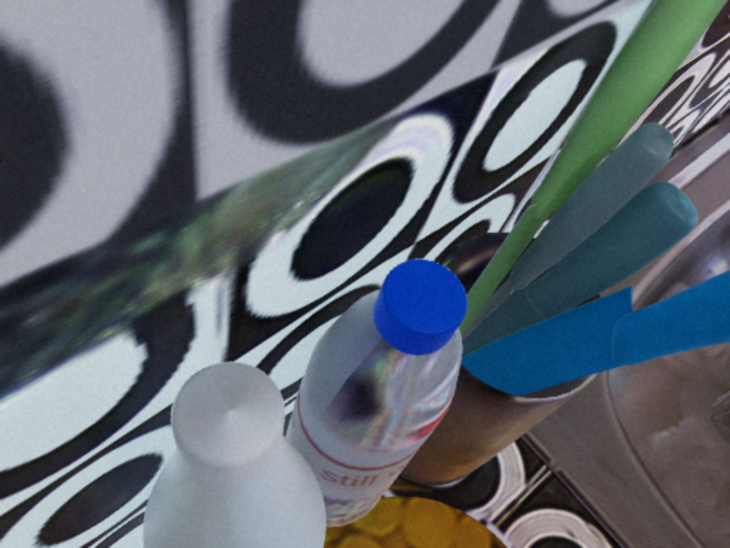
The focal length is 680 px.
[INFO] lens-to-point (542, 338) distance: 34 centimeters
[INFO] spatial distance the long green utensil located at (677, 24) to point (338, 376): 18 centimeters
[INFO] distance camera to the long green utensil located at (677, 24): 24 centimeters
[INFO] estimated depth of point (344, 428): 27 centimeters
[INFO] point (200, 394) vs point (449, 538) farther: point (449, 538)
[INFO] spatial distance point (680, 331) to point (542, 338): 9 centimeters
